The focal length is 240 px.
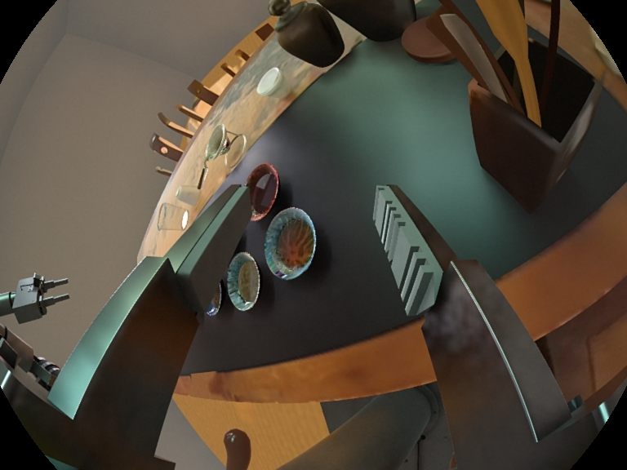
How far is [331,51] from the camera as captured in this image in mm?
279

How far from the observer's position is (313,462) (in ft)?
0.784

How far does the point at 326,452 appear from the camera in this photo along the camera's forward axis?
0.263 m

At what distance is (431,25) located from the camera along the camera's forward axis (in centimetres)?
6.8

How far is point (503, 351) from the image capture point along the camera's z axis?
0.020 m

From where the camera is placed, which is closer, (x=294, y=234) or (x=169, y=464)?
(x=169, y=464)

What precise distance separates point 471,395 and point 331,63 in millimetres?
402

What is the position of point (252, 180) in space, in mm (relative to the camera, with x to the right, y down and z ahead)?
(-94, -84, 354)

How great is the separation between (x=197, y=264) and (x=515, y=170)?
0.569 feet

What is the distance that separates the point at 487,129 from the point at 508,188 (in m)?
0.069

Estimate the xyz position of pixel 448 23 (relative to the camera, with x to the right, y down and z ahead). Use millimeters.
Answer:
(57, -89, 61)

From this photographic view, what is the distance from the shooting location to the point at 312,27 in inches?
9.19

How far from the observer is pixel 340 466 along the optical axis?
229 mm

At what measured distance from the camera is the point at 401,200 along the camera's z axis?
0.212 feet

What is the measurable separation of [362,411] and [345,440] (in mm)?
124

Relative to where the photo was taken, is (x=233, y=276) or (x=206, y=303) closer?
(x=206, y=303)

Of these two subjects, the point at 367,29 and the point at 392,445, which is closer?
the point at 367,29
